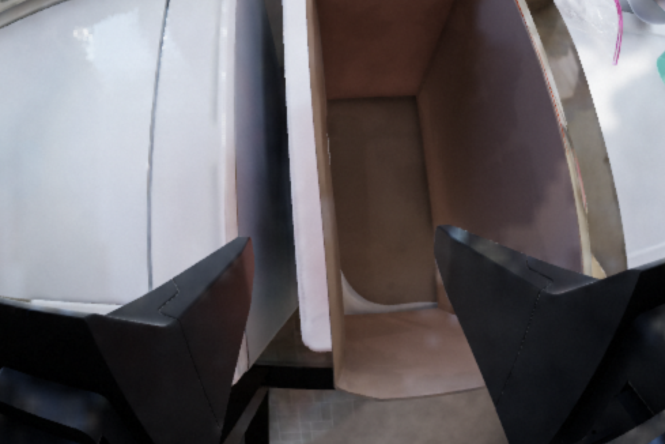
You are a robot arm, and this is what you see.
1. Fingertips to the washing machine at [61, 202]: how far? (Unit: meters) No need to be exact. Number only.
0.39
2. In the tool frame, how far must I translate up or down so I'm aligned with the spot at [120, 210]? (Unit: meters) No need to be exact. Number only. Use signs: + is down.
+0.09
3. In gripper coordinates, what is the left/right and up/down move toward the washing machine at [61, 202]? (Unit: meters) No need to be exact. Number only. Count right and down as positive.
[-0.30, +0.09]
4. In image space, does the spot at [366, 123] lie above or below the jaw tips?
above
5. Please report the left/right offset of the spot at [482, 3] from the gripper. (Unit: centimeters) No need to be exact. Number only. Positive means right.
+9
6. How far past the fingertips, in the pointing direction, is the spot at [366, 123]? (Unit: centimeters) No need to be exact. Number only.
26
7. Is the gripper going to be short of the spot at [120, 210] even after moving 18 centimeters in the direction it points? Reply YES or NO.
YES
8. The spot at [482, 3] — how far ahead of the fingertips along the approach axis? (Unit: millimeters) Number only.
103
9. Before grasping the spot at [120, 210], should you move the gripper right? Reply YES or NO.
NO
